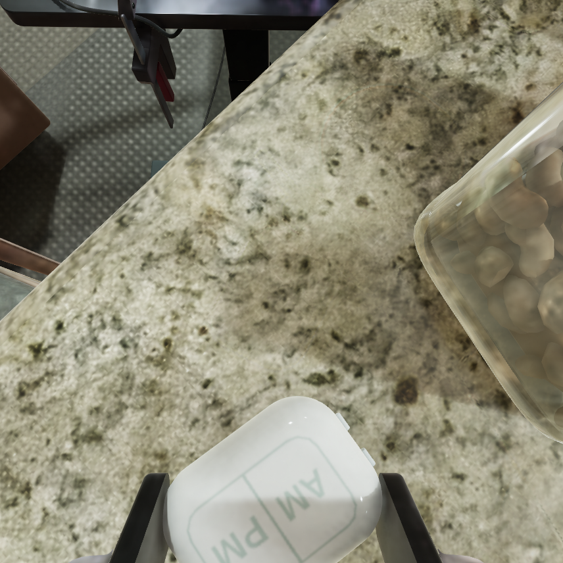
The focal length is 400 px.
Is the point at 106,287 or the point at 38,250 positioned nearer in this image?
the point at 106,287

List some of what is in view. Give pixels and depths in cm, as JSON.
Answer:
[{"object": "white pill box", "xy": [304, 517], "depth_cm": 10.8}]

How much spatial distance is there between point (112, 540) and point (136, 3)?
1.775 ft

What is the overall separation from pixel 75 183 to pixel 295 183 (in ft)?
4.022

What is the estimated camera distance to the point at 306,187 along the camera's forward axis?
0.193 meters

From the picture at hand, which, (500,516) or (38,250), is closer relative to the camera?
(500,516)

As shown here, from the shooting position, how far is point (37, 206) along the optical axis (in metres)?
1.197

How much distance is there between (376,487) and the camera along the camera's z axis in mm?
113

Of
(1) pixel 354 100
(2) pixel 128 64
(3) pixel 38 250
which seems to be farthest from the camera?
(2) pixel 128 64

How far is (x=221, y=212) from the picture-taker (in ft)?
0.624

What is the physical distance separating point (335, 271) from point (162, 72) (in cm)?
52.6

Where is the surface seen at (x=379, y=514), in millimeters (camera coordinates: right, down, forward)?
(27, 65, 113)

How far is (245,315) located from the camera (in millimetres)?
182

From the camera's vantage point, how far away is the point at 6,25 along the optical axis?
1303 mm

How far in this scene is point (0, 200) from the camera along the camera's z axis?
1.198m

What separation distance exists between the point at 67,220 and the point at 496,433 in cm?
127.7

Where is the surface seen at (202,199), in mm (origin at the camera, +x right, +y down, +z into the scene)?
(-38, -39, 191)

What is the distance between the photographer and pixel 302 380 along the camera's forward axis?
0.177 metres
